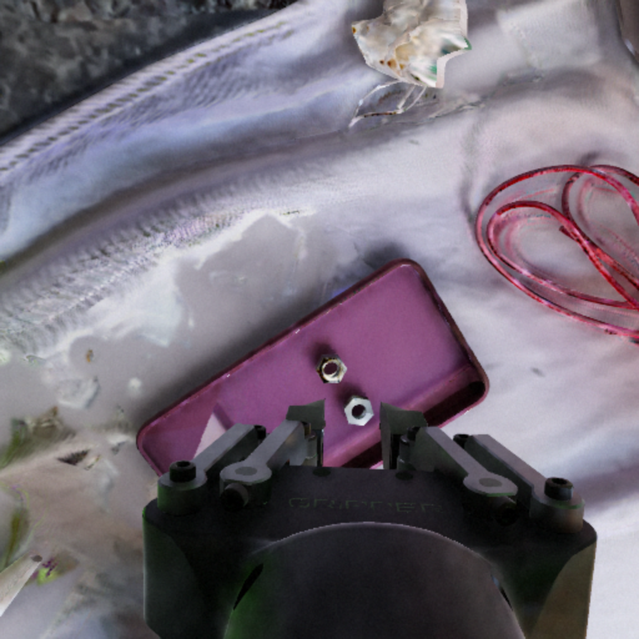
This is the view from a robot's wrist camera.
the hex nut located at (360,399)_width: 0.013 m
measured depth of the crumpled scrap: 0.238 m
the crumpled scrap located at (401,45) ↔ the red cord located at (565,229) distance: 0.112 m
